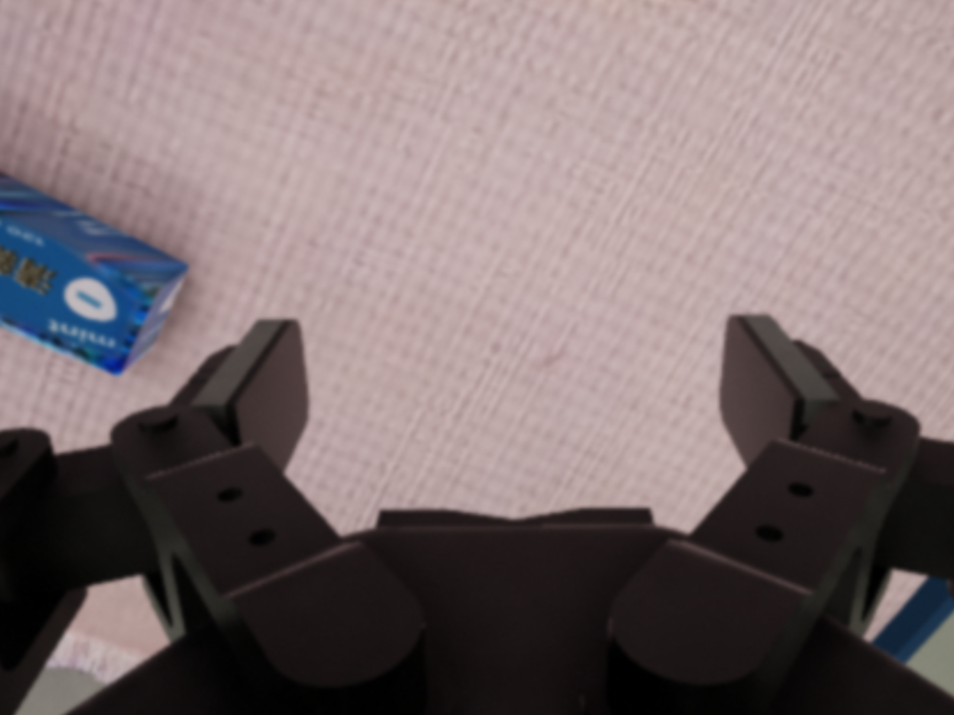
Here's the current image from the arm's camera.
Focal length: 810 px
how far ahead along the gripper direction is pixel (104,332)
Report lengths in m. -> Approx. 0.191 m.
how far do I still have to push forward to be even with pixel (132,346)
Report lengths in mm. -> Around 192 mm forward.
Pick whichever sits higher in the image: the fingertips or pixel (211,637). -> In the image, the fingertips appear higher than pixel (211,637).
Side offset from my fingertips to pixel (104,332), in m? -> My estimate is 0.181 m to the left.
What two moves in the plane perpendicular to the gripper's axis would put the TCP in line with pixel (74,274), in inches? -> The sideways and vertical offset from the gripper's axis to pixel (74,274) is 7.5 in to the left and 1.9 in down.
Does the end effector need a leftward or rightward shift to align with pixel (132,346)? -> Left!
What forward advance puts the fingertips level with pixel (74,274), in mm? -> 192 mm ahead.
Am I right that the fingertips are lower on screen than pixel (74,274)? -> Yes.
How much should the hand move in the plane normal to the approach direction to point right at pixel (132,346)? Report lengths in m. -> You'd move 0.171 m to the left and 0.081 m down.
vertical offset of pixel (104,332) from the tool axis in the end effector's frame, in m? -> It's 0.074 m down.
